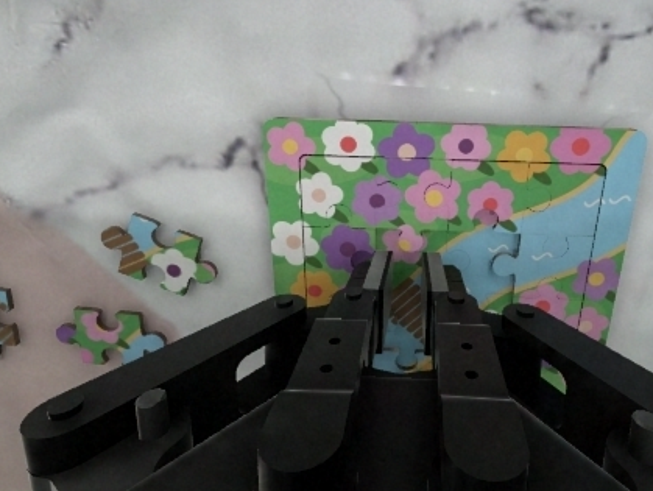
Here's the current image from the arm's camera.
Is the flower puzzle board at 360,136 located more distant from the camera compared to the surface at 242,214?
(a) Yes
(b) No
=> b
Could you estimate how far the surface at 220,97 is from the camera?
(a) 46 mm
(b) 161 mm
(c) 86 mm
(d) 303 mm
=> b
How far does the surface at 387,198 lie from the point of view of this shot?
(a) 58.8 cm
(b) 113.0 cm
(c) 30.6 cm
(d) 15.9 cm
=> d
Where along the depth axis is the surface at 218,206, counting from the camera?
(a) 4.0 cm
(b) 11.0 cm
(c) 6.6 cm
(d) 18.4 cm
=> d
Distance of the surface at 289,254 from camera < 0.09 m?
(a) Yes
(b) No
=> b
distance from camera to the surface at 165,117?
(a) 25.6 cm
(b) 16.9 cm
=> b
